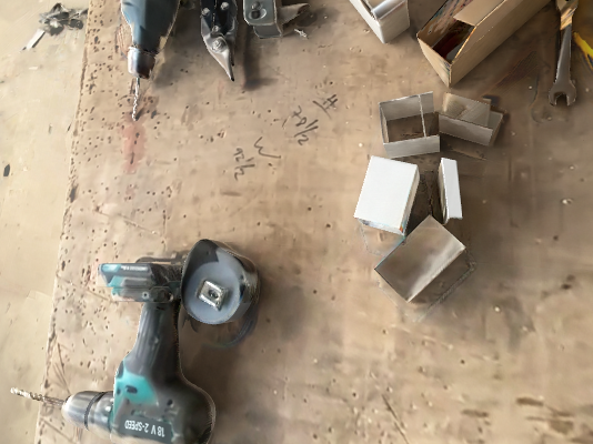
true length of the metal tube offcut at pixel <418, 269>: 74mm
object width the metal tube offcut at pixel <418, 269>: 45mm
